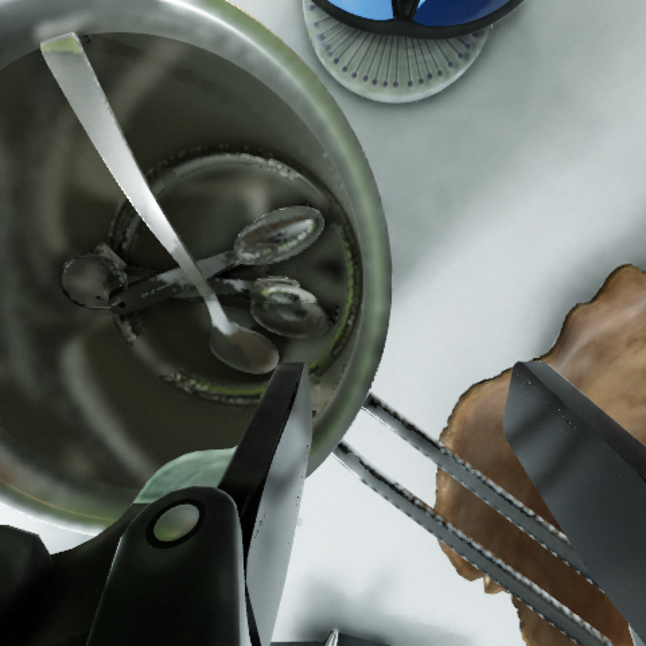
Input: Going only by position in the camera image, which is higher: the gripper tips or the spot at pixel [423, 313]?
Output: In the camera image, the spot at pixel [423, 313] appears higher than the gripper tips.
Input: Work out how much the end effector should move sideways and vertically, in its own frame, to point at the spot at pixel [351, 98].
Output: Left by 1 inch; up by 4 inches.
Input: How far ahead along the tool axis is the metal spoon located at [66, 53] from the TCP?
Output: Roughly 2 inches.
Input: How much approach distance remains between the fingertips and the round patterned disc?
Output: Roughly 6 inches.
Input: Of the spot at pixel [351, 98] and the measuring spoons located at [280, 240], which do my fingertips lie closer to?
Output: The measuring spoons located at [280, 240].
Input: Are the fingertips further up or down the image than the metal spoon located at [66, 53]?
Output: The fingertips are further down in the image.
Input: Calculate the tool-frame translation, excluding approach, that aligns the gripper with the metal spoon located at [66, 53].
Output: Left by 4 inches; up by 3 inches.
